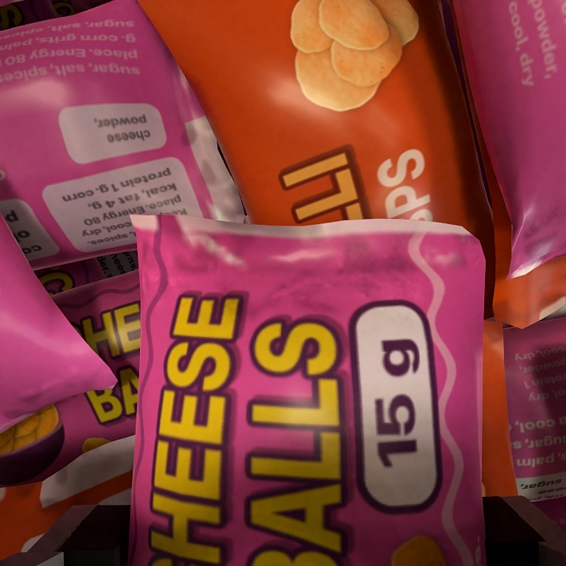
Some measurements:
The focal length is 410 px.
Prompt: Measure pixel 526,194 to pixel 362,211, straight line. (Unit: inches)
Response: 1.6in.

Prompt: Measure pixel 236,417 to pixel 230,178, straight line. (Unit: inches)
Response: 3.1in.

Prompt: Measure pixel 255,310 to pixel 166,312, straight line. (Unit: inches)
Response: 0.7in.

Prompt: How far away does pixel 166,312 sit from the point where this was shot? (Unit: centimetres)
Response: 7.7cm.

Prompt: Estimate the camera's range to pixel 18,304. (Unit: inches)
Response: 3.7in.

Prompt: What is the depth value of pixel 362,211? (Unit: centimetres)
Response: 11.5cm.

